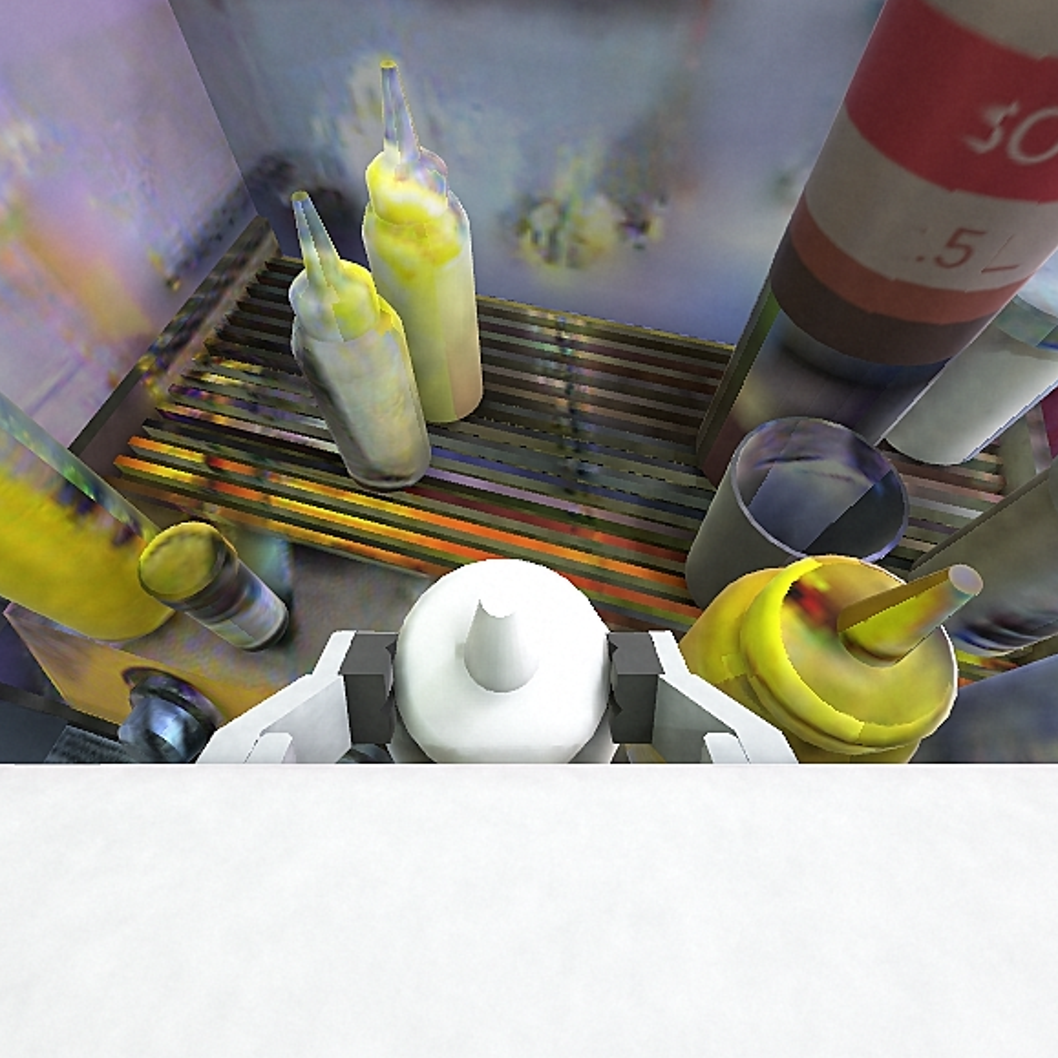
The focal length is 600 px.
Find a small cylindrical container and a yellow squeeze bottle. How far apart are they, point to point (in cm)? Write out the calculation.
Small cylindrical container: at (185, 565), depth: about 25.0 cm
Yellow squeeze bottle: at (401, 222), depth: about 26.6 cm
Gap in the image plane: about 17.4 cm
Depth gap = 26.6 - 25.0 = 1.6 cm
Distance = sqrt(gap in the image plane^2 + depth gap^2) = sqrt(17.4^2 + 1.6^2) = 17.5 cm
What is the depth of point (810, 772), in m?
0.085
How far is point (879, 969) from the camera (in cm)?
6.1
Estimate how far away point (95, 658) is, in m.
0.341
